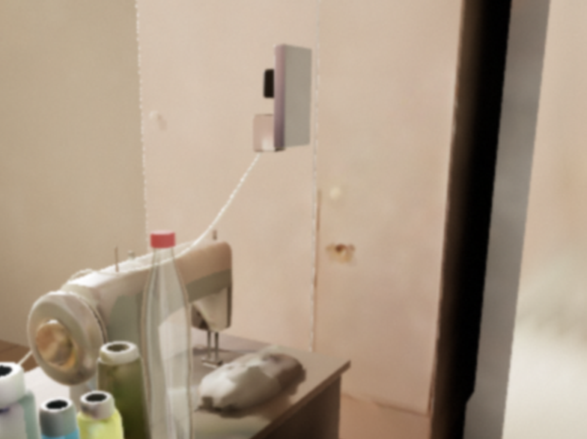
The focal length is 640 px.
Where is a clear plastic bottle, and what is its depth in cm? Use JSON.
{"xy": [173, 436], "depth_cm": 82.4}
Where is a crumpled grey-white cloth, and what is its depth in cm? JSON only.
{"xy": [215, 388], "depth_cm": 104.9}
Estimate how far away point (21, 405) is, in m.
0.542
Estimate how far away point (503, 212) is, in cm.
203.6
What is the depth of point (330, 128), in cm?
169.9
